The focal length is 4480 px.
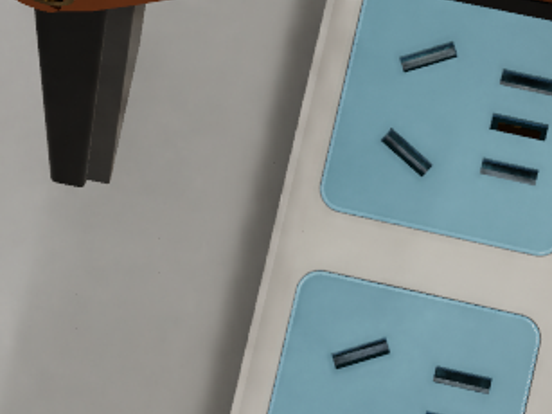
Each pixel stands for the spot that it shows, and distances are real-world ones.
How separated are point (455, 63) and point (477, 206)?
0.020 m

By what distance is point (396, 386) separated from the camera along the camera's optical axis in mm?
605

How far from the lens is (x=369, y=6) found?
0.613 metres

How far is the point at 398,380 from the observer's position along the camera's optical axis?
605mm

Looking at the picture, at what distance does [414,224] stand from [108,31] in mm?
98

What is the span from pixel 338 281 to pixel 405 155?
0.066 ft

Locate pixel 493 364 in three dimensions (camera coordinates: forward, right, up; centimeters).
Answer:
(60.5, 2.9, -2.1)

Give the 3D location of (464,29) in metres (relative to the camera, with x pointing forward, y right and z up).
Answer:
(0.613, 0.026, 0.024)

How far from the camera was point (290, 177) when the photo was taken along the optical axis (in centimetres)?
61.1

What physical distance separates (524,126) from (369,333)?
0.038 m

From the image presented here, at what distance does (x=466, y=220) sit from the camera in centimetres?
60.8

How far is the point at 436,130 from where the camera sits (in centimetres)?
61.0

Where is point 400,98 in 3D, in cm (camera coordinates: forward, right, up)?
(61.1, 1.7, 1.5)

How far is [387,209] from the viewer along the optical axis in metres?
0.609

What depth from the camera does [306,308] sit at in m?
0.607

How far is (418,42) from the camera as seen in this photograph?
612 millimetres

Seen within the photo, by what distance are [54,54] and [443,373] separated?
102 millimetres
